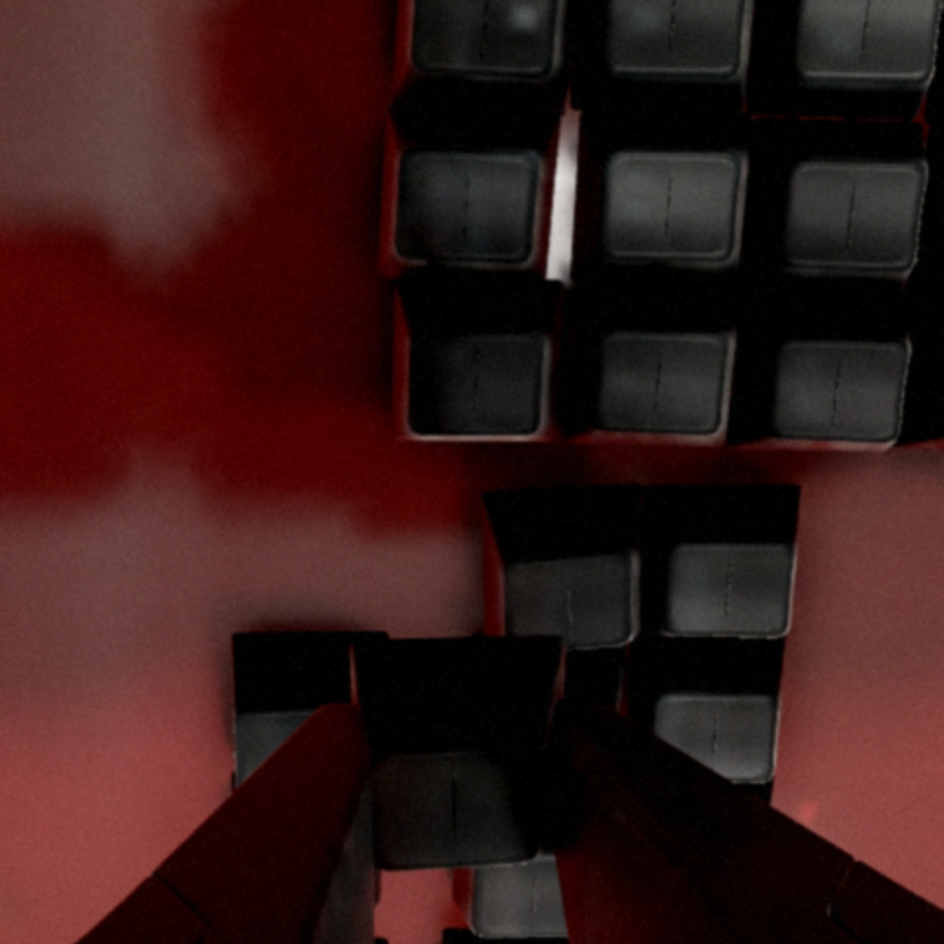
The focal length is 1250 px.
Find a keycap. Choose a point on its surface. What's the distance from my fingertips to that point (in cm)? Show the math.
Where the fingertips would meet: pixel (443, 762), depth ≈ 10.8 cm
Keycap: pixel (496, 767), depth ≈ 9.8 cm
Ahead = object depth − fingertip depth = 9.8 − 10.8 = -1.0 cm
Right of the fingertips ≈ 0.4 cm
Down from the fingertips ≈ -0.2 cm
Total distance = √(ahead² + right² + down²) = √((-1.0)² + 0.4² + (-0.2)²) = 1.1 cm
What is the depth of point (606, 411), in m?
0.132
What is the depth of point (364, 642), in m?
0.107
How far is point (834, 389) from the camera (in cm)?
13.1
